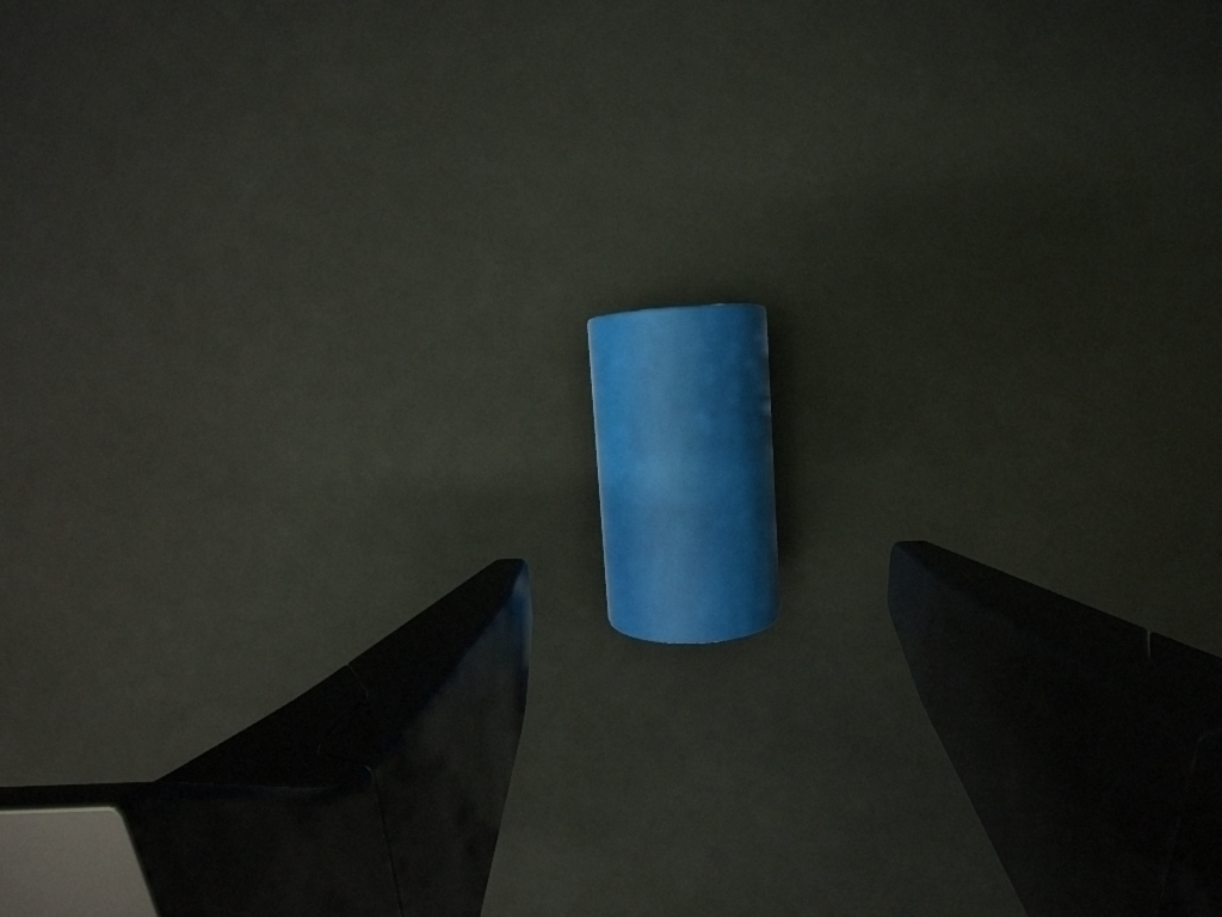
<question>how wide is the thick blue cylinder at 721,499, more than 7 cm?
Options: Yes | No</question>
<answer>No</answer>
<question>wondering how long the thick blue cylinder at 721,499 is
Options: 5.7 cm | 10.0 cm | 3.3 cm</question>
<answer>5.7 cm</answer>
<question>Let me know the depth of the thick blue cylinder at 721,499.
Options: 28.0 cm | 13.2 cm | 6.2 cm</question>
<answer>13.2 cm</answer>
